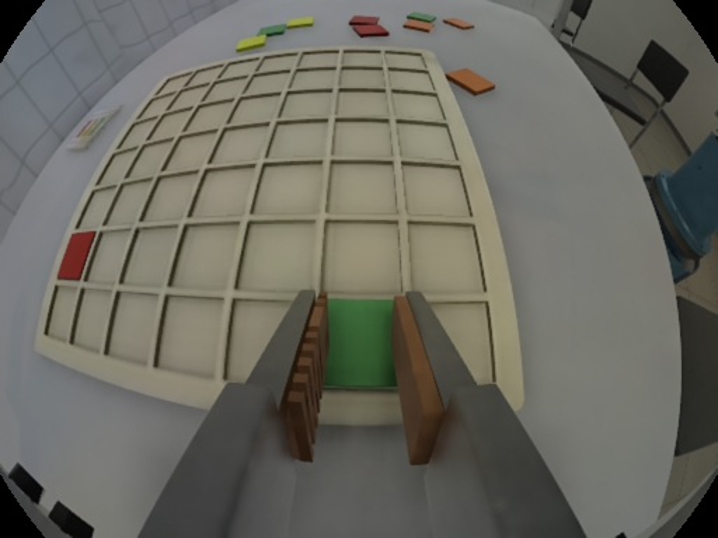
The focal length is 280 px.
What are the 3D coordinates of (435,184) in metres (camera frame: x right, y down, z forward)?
(0.030, -0.034, 0.106)

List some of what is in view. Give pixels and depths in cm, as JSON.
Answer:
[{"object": "small pattern card", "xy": [84, 135], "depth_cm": 14.1}, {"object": "orange square tile", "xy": [469, 80], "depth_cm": 14.3}, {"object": "red square tile", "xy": [73, 265], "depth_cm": 8.7}]

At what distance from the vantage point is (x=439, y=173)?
0.358 ft

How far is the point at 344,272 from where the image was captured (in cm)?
9.1

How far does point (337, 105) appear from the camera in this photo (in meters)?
0.128

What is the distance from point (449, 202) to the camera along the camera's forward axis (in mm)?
103

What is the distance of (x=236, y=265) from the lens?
0.089 meters

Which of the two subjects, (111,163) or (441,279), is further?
(111,163)

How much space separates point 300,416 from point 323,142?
11.1 cm

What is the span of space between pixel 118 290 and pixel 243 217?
0.200 ft

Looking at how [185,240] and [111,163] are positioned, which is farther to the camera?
[111,163]

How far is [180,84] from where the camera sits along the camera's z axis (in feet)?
0.496

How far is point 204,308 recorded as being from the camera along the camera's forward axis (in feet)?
0.280

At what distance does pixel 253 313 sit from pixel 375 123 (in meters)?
0.099

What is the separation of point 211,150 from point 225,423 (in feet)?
0.413

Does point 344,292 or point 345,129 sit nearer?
point 344,292

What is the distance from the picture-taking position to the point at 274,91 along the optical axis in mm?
132

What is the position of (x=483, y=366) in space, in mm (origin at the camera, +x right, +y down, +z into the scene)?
(38, 30, 79)
